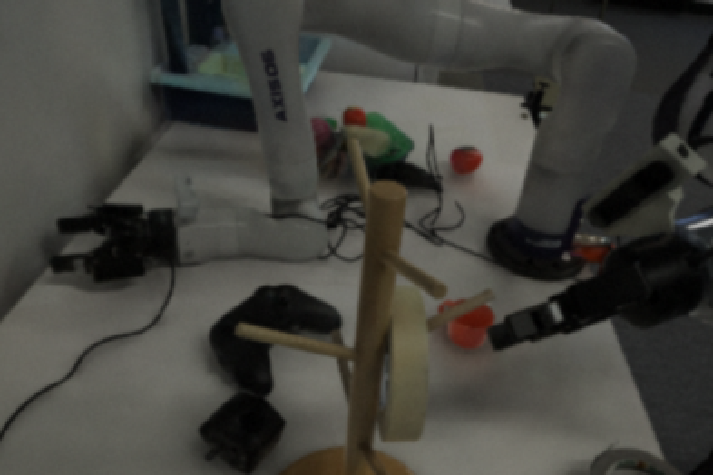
1. Is the small black faceted block more than 5 centimetres in width?
A: Yes B: No
A
